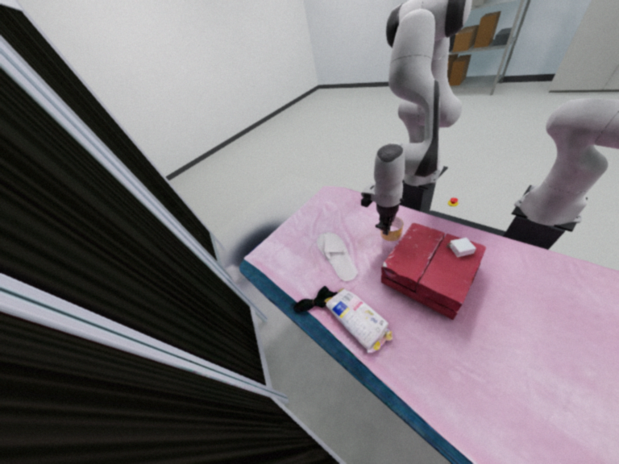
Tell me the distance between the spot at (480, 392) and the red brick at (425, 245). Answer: Just about 406 millimetres.
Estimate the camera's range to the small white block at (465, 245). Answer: Its depth is about 666 millimetres.
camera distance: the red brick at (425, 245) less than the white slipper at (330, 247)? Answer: Yes.
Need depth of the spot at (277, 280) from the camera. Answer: Roughly 901 millimetres from the viewpoint.
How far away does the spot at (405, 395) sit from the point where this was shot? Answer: That's 562 millimetres.
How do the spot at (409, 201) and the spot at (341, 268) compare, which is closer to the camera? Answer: Going with the spot at (341, 268).
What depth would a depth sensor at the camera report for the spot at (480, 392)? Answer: About 533 millimetres from the camera.
